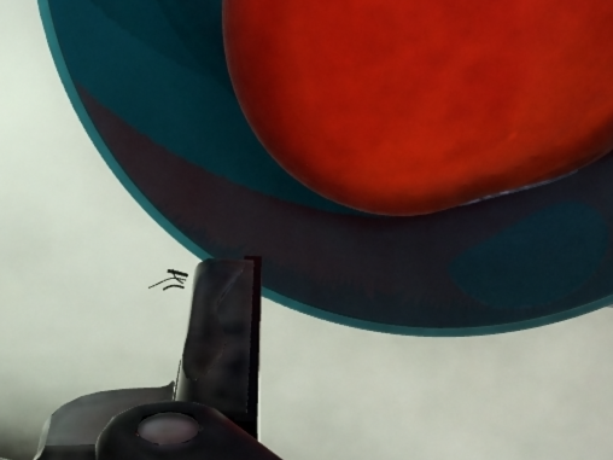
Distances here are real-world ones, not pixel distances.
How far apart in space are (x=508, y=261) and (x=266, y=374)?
0.088m

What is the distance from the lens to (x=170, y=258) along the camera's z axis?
298 millimetres

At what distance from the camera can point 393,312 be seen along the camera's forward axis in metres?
0.219

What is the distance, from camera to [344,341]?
30.5cm

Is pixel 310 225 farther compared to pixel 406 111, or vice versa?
pixel 310 225

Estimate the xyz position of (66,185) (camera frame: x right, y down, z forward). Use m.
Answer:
(-0.047, -0.009, 0.293)

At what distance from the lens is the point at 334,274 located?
226 mm

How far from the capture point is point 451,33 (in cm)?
20.2

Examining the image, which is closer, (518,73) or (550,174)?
(518,73)

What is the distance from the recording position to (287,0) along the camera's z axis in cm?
20.7

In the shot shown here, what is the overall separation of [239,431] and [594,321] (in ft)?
0.640

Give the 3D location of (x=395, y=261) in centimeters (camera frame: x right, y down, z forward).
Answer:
(1.4, 0.5, 23.5)

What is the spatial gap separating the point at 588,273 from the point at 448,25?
1.77 inches

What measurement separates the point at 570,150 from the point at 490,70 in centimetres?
2.6

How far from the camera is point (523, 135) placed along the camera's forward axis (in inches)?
8.51

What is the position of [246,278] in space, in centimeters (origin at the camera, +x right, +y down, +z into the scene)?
(-0.6, 0.5, 15.4)

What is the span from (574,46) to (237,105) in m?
0.082

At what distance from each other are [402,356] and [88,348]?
0.064 meters

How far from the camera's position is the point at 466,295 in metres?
0.224

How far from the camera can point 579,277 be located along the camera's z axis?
221mm
